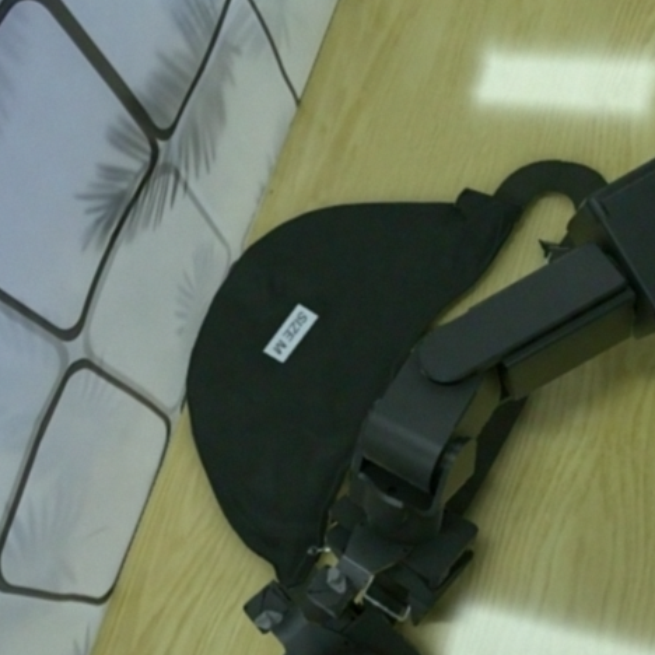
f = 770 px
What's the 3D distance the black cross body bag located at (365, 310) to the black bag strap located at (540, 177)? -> ~218mm.
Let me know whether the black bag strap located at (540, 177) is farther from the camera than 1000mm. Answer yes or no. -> No.
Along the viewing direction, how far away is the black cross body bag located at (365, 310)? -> ~756mm.
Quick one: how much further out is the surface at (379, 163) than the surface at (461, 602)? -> ~227mm.
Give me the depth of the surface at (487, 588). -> ~622mm.
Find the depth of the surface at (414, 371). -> ~538mm.
